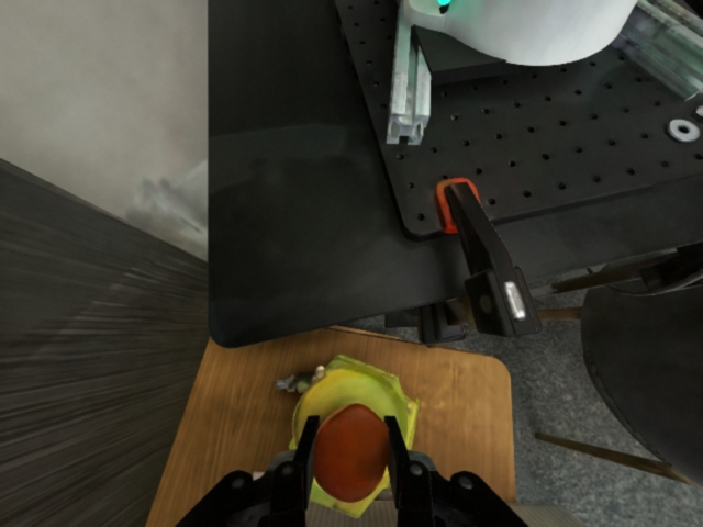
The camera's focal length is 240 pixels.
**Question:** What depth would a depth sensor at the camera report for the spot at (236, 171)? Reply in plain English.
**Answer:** 193 millimeters.

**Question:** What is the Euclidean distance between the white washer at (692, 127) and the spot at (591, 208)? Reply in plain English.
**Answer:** 91 millimeters or so.

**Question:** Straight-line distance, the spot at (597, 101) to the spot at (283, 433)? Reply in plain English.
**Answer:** Just about 387 millimeters.

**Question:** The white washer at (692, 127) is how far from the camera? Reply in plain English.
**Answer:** It's about 170 millimeters away.

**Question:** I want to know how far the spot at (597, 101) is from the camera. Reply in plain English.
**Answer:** Depth: 184 millimeters.

